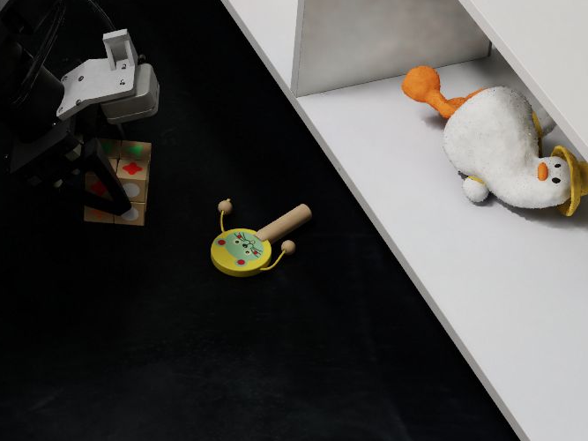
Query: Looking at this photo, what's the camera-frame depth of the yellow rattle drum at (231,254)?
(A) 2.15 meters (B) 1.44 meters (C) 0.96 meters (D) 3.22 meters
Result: A
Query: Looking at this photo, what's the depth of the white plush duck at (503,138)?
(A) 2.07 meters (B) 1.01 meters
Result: A
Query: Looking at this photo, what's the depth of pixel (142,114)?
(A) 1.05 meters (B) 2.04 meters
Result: B
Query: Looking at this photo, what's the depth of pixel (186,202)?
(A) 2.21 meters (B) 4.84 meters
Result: A
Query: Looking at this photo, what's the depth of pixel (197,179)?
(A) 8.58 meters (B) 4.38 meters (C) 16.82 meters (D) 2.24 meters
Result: D
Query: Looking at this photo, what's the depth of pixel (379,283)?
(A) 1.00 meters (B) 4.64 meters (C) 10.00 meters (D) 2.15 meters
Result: D
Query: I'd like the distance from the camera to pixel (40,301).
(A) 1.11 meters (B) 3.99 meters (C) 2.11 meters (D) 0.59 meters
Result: C
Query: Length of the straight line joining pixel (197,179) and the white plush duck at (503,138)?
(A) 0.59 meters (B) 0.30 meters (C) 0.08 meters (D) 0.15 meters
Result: B
